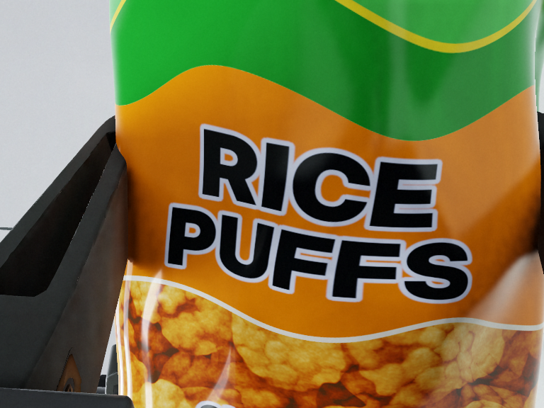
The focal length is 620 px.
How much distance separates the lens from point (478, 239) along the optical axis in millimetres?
96

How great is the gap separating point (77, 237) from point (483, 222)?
0.06 m

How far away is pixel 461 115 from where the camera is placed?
0.09 metres

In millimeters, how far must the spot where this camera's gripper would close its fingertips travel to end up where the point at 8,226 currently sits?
748

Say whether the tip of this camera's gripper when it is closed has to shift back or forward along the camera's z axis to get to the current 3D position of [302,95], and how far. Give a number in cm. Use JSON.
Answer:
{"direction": "back", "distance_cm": 3.7}

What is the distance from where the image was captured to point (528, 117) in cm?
9.7

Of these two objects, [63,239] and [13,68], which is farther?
[13,68]

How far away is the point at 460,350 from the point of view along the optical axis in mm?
101

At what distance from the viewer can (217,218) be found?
9.9 centimetres

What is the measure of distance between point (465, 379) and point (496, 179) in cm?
3.4

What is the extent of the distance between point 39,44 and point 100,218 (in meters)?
0.75

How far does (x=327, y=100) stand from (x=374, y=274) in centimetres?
2.9

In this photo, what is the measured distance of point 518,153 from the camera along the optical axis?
9.7cm

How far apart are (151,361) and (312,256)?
38 mm

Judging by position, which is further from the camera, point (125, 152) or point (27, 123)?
point (27, 123)

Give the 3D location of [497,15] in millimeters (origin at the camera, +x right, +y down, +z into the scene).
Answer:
(32, -27, 88)

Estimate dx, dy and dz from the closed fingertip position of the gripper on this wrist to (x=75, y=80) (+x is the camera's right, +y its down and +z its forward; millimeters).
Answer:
(-259, -140, 648)

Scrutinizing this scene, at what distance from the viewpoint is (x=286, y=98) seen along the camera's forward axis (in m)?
0.09

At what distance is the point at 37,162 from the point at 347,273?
0.75 m

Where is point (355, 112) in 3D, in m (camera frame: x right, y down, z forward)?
(0.012, -0.013, 0.087)

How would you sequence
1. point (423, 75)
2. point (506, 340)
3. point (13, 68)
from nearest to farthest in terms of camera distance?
point (423, 75), point (506, 340), point (13, 68)

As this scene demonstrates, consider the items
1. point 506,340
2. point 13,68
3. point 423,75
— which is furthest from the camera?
point 13,68

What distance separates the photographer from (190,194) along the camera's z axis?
101 mm

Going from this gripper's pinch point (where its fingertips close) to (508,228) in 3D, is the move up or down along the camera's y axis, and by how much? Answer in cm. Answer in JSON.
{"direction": "down", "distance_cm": 1.8}

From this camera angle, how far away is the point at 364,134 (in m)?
0.09

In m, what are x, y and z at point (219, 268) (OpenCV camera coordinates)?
(-0.008, 0.011, 0.101)
